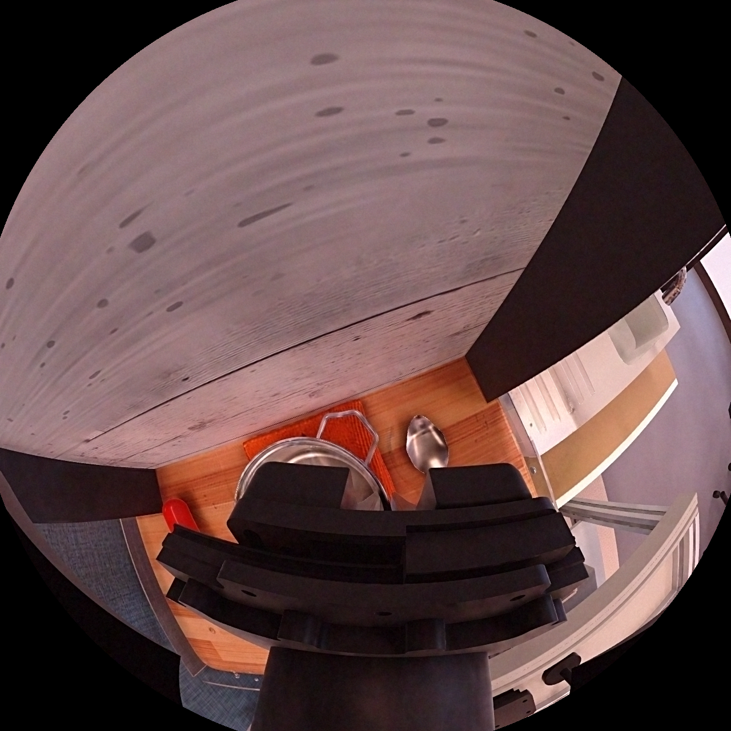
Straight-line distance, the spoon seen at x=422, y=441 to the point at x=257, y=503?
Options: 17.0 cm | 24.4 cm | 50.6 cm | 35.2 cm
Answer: 17.0 cm
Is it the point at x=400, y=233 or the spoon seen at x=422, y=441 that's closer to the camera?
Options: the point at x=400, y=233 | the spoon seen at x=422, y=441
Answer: the point at x=400, y=233
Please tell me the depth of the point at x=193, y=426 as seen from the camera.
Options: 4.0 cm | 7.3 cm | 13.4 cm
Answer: 13.4 cm
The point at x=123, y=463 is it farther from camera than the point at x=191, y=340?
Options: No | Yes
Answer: Yes
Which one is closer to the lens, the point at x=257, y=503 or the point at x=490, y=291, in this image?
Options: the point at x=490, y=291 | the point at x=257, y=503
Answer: the point at x=257, y=503
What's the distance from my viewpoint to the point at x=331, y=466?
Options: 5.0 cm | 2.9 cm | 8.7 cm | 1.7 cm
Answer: 5.0 cm
